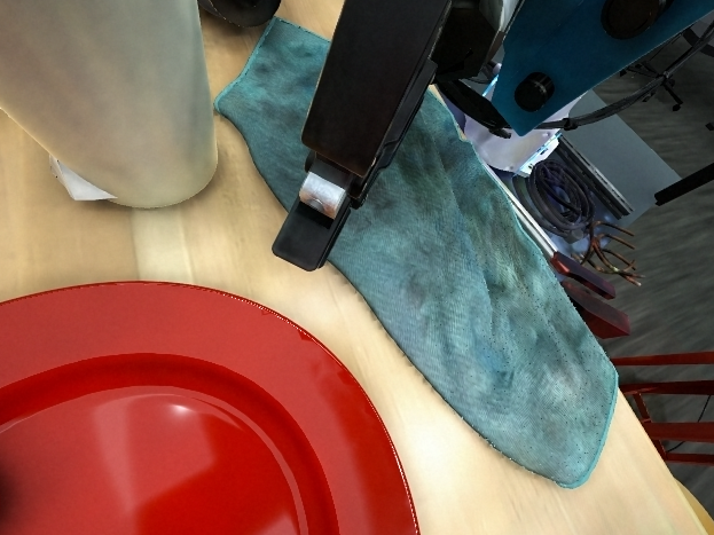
The range offset of point (478, 130) beyond the small white paper at (76, 191) is 370 millimeters.
Comparing the blue cloth at (489, 339) with point (218, 347), the object at greater depth is the blue cloth at (489, 339).
The distance from the camera to point (266, 80) is 250 millimeters.
